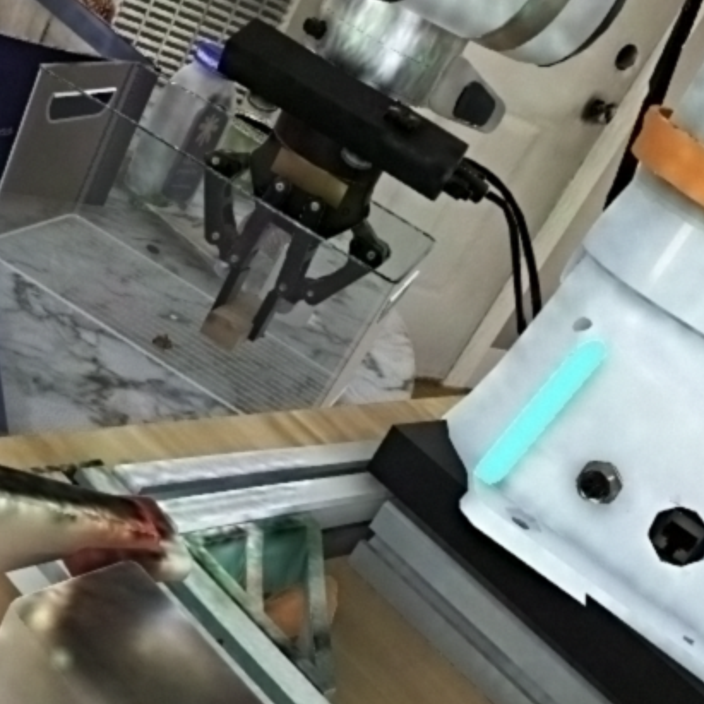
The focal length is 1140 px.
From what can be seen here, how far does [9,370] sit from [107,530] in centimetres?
29.7

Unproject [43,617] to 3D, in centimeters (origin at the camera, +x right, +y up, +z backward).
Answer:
(-8.3, -7.1, -29.7)

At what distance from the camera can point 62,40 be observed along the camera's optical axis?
932 millimetres

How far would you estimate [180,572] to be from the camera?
36.1cm

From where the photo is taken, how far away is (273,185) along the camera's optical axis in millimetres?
723

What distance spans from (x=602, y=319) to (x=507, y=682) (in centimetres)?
15.3

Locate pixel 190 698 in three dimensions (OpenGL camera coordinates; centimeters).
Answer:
(-4.3, -9.4, -30.0)

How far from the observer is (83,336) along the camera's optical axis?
69.3 cm

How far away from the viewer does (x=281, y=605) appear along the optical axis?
1.285ft

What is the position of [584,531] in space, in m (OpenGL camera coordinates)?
(0.095, -0.074, -0.471)

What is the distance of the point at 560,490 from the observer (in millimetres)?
474

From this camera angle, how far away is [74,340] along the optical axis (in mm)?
683

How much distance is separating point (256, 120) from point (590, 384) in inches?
30.86

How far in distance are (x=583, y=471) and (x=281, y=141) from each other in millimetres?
328

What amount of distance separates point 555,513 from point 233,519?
140 mm

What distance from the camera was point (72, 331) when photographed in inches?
27.23

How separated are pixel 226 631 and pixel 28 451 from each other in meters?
0.147

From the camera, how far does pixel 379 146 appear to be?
620 millimetres
